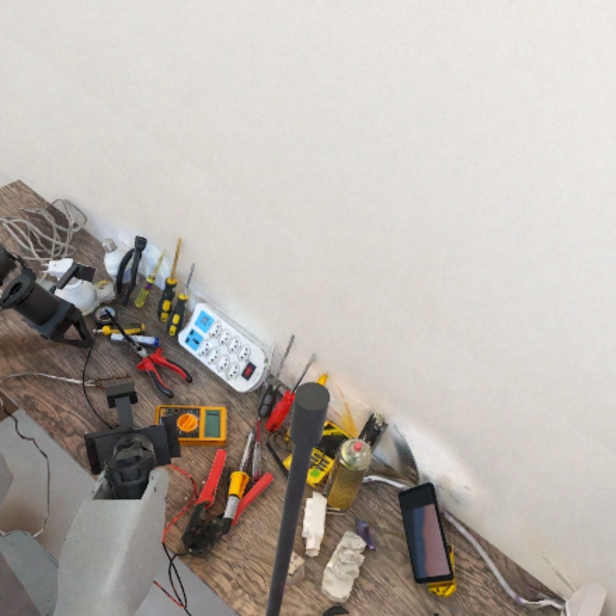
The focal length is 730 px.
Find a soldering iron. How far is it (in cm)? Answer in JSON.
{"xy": [236, 490], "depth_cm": 123.4}
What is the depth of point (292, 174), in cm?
102.2
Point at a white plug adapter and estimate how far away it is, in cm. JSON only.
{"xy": [313, 547], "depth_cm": 120.8}
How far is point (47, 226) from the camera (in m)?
1.584
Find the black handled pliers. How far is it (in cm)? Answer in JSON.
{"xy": [135, 267], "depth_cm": 142.4}
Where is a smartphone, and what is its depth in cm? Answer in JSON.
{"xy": [431, 563], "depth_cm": 119.9}
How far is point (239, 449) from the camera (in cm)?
131.9
